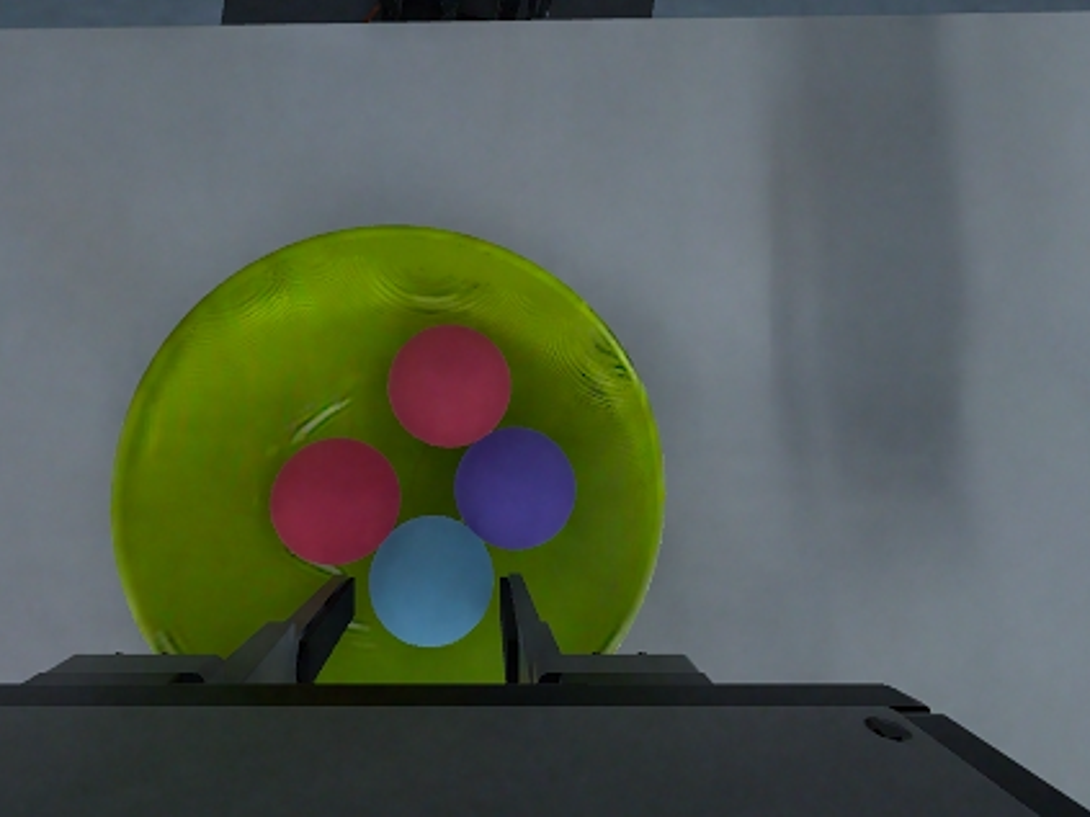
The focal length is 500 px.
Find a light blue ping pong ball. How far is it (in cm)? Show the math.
Location: (444, 588)
Opposite edges: (386, 536), (476, 626)
Apparent size = √((476 − 386)² + (626 − 536)²) = 127 px
Actual size ≈ 3.8 cm
Depth = focal length × actual size ÷ apparent size = 500 × 3.8 ÷ 127 = 15.0 cm
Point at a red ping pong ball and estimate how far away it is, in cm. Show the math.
Location: (447, 374)
Opposite edges: (387, 386), (510, 386)
Apparent size = 510 − 387 = 123 px
Actual size ≈ 3.7 cm
Depth = focal length × actual size ÷ apparent size = 500 × 3.7 ÷ 123 = 15.0 cm
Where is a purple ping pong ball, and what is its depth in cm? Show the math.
Location: (521, 470)
Opposite edges: (514, 428), (514, 548)
Apparent size = 548 − 428 = 120 px
Actual size ≈ 3.6 cm
Depth = focal length × actual size ÷ apparent size = 500 × 3.6 ÷ 120 = 15.0 cm
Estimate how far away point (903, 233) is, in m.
0.214
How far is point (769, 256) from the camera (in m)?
0.205
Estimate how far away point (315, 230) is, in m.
0.180
